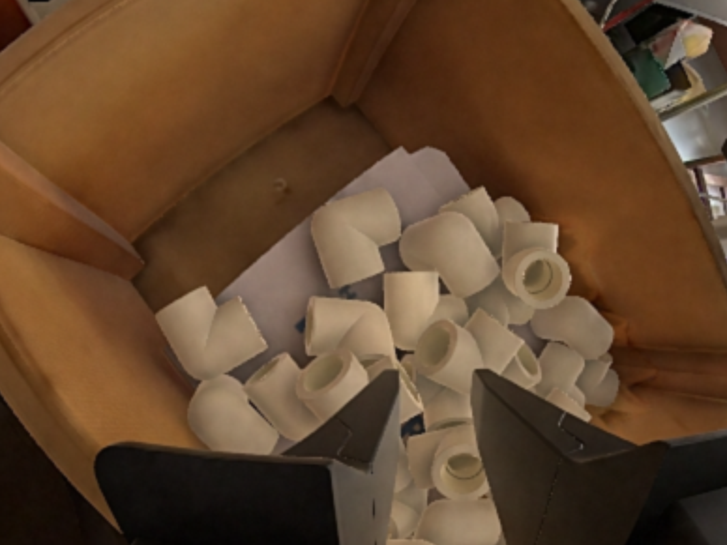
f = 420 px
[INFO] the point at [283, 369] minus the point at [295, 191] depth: -6 in.
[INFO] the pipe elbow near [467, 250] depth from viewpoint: 9 in.
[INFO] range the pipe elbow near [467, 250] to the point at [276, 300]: 5 in.
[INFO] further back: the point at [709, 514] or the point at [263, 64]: The point at [263, 64].
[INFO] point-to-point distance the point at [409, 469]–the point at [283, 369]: 4 in.
